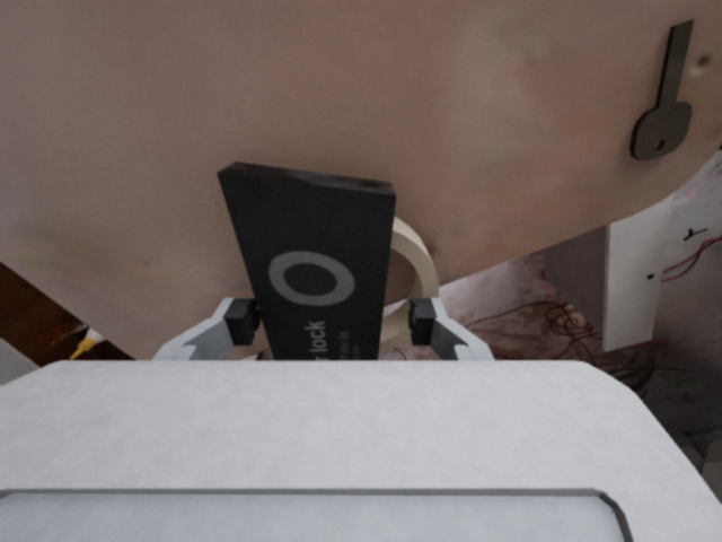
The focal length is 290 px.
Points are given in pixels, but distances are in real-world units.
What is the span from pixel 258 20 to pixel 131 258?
5.72 inches

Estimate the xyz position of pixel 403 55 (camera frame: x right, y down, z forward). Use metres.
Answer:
(0.018, -0.091, 0.121)

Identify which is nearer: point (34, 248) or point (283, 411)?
point (283, 411)

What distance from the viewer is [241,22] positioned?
4.52 inches

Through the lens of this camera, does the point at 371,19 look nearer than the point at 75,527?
No

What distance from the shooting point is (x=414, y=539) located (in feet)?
0.200

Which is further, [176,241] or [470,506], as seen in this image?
[176,241]

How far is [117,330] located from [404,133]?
230 mm

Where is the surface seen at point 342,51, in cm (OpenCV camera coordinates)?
(-0.8, -9.3, 12.0)

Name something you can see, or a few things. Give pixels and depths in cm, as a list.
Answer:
- small key [666, 128]: 13.5 cm

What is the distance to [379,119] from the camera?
5.27 inches

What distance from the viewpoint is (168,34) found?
0.116 m

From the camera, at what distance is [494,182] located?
150 millimetres

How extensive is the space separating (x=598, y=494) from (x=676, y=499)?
1.6 cm

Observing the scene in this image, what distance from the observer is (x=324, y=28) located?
11.6 cm

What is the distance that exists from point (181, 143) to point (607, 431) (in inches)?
7.73

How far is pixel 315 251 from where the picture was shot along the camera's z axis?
12.3cm

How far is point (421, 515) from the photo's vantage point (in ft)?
0.211
